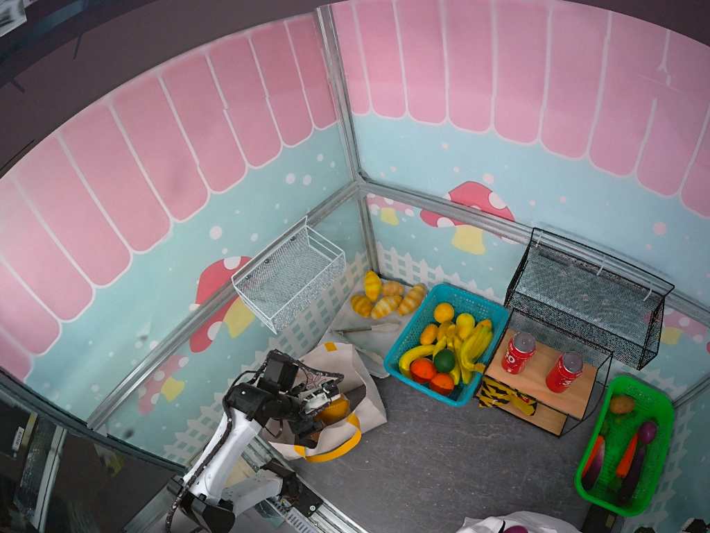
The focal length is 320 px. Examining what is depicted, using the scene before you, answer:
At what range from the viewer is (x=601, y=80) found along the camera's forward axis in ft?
1.23

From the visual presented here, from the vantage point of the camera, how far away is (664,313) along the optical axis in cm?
51.1

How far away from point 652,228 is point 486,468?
27.71 inches

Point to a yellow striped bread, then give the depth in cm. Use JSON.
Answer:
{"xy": [371, 279], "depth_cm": 114.9}

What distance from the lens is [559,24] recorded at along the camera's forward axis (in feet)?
1.18

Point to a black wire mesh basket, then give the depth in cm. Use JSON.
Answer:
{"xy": [507, 296], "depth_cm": 62.4}

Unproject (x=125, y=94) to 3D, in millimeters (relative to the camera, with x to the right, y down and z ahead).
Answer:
(-396, -298, 400)

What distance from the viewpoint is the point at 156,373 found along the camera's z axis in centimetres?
64.9

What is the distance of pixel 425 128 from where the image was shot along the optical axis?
0.70 m

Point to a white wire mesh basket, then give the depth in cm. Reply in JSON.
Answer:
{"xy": [267, 259], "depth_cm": 76.3}

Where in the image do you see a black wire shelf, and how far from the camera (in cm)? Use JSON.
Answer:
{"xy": [538, 367], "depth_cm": 69.3}

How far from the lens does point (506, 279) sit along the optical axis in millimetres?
845

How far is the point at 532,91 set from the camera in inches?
18.98

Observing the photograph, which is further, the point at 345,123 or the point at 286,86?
the point at 345,123

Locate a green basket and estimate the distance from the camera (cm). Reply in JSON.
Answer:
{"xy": [663, 414], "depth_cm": 55.7}

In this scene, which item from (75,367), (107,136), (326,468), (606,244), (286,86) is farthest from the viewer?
(326,468)

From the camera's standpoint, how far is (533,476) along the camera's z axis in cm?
63.7

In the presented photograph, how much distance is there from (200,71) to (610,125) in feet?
2.53

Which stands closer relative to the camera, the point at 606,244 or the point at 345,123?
the point at 606,244

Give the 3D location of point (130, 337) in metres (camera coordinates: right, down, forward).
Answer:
(-0.488, 0.155, 0.571)

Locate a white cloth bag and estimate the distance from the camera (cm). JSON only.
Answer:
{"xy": [343, 358], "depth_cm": 84.4}

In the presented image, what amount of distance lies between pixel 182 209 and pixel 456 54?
63.8cm

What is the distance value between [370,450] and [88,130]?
3.205ft
